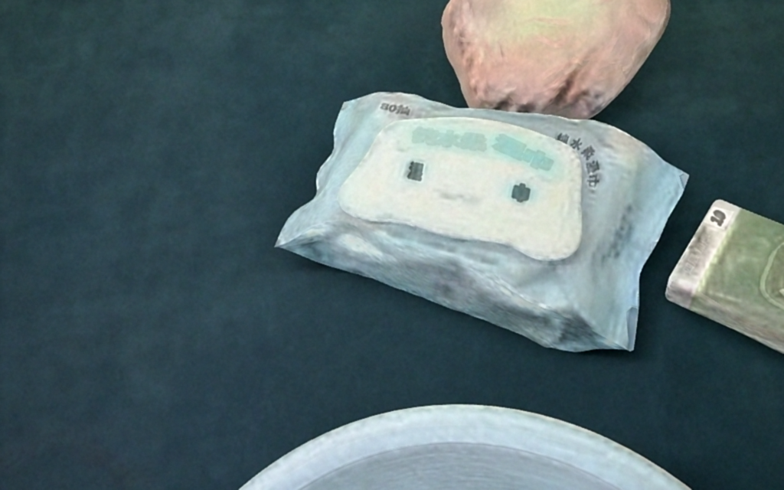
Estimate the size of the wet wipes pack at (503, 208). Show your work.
Physical size ≈ 17.8 cm
Edges: (333, 146), (646, 261)
Apparent size = √((646 − 333)² + (261 − 146)²) = 333 px
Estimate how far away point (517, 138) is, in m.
0.370
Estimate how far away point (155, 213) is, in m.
0.464
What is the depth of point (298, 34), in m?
0.506
